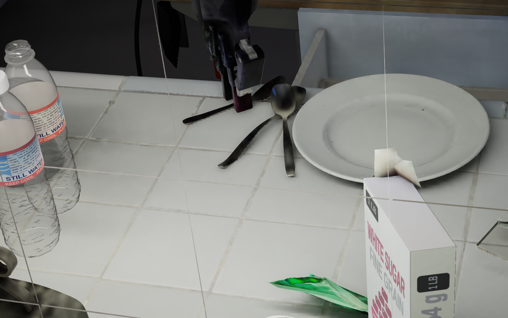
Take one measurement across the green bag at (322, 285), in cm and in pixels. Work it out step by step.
Physical size ≈ 1.9 cm
Opposite edges: (318, 297), (325, 277)
Apparent size = √((325 − 318)² + (297 − 277)²) = 21 px
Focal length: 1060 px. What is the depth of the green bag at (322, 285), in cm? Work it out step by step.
Distance from the camera = focal length × physical size / apparent size = 1060 × 1.9 / 21 = 95.9 cm
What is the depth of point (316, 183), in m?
1.115
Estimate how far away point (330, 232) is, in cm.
104.8
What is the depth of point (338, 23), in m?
1.564
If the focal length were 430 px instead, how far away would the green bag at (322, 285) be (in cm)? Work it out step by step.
Distance from the camera = focal length × physical size / apparent size = 430 × 1.9 / 21 = 38.9 cm
